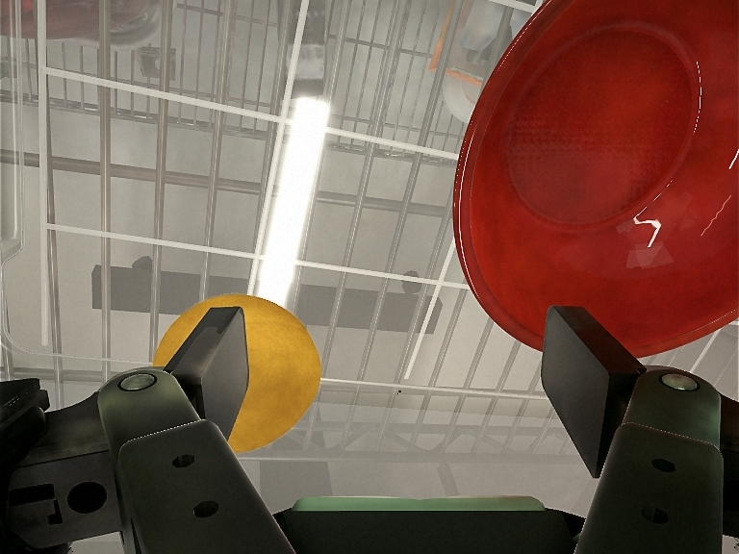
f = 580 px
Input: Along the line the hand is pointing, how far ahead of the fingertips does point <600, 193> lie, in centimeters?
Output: 12.1
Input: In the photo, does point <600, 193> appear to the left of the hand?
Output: No.
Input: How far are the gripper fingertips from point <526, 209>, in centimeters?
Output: 13.2
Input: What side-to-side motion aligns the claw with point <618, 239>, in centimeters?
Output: 10.7 to the right
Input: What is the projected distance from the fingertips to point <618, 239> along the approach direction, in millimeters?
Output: 121
